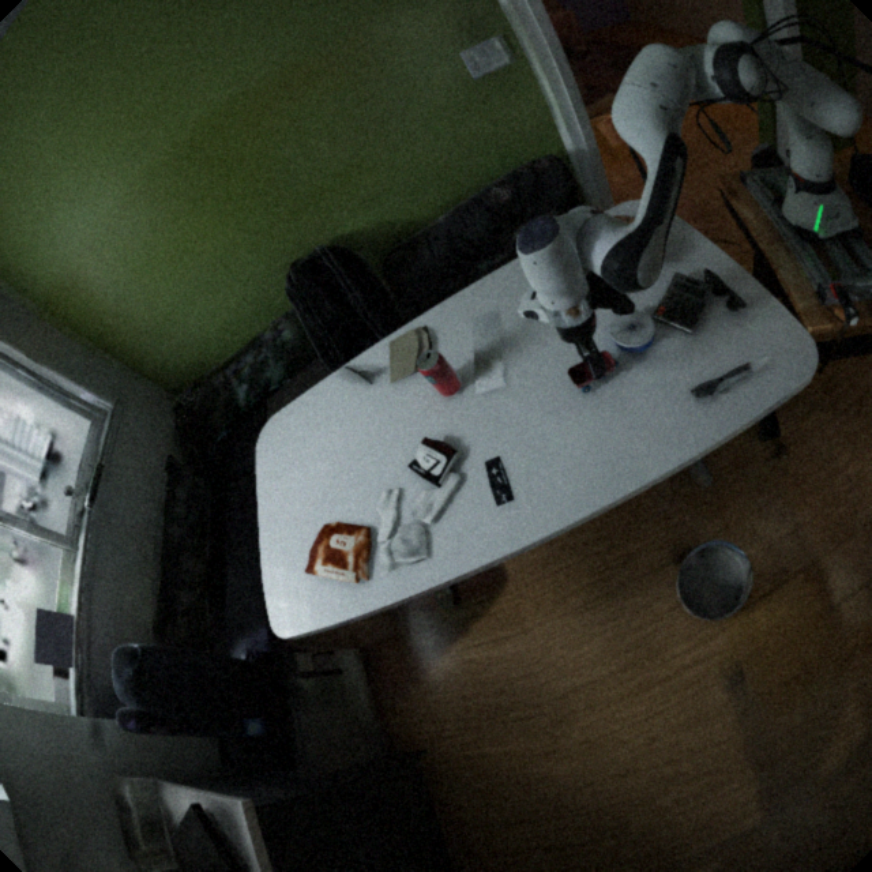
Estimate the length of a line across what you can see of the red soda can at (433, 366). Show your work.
True span: about 13.0 cm
Edges: (421, 352), (456, 392)
Span in pixels = sqrt((456 - 421)^2 + (392 - 352)^2) = 53 px
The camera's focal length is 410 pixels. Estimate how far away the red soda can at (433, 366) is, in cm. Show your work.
Depth = focal length * true span / span in pixels = 410 * 13.0 / 53 = 100.6 cm
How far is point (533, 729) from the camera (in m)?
1.167
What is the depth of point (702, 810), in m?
0.744
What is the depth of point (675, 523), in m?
1.257
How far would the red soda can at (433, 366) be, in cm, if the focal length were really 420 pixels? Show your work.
Depth = focal length * true span / span in pixels = 420 * 13.0 / 53 = 103.0 cm
